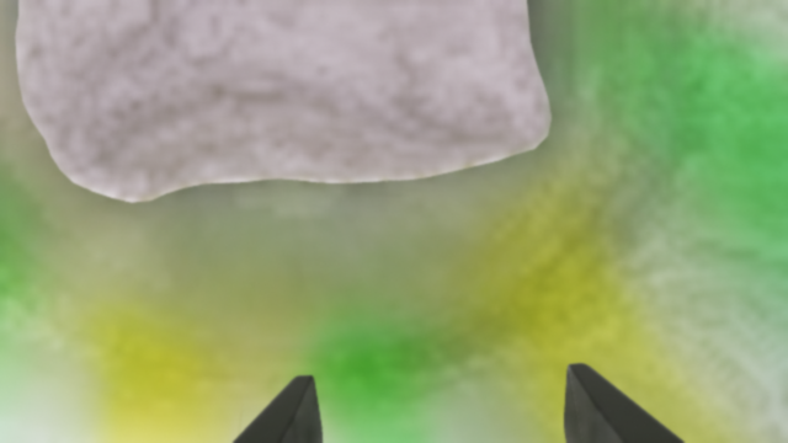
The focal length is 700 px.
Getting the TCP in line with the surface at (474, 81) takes 1.9 centimetres right and 0.7 centimetres up.
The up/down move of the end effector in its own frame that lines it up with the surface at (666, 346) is 10.7 centimetres down.
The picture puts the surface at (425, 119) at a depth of 25.2 centimetres.
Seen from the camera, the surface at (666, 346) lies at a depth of 29.6 centimetres.
